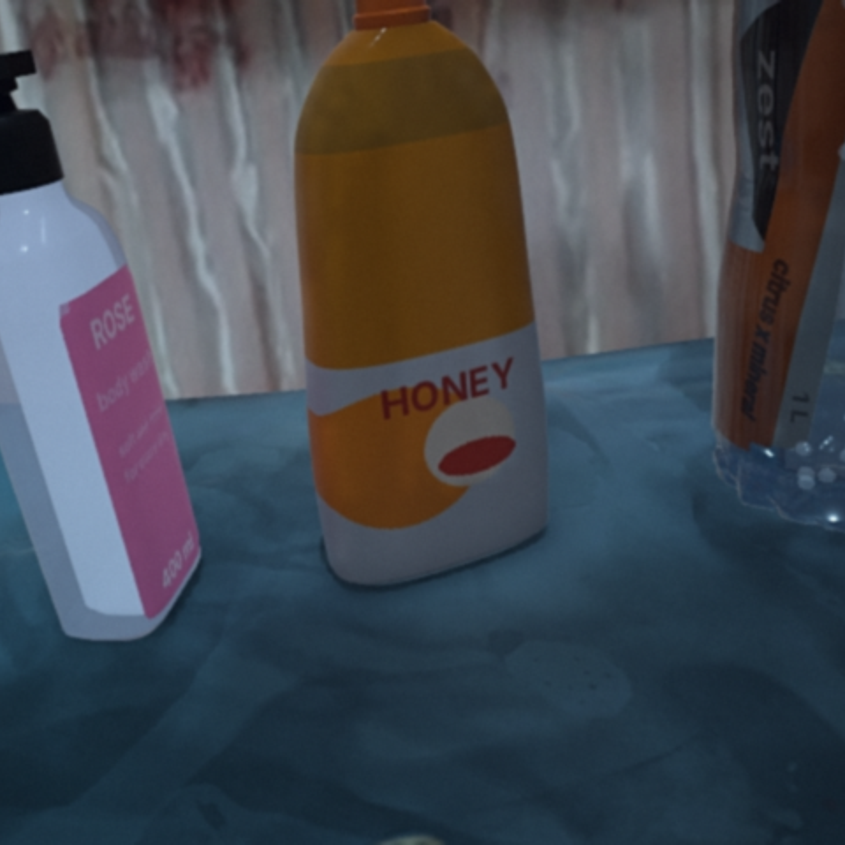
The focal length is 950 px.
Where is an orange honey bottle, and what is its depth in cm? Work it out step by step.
Location: (465, 342)
Edges: (301, 298), (529, 278)
Span in pixels = √((529 − 301)² + (298 − 278)²) = 229 px
Physical span ≈ 8.3 cm
Distance = focal length × physical span / span in pixels = 950 × 8.3 / 229 = 34.4 cm
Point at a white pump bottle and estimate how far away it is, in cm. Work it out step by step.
Location: (92, 367)
Edges: (17, 191), (131, 638)
Span in pixels = √((131 − 17)² + (638 − 191)²) = 461 px
Physical span ≈ 16.2 cm
Distance = focal length × physical span / span in pixels = 950 × 16.2 / 461 = 33.4 cm
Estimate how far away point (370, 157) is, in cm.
30.6
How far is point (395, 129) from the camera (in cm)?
30.5
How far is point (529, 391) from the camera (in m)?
0.360
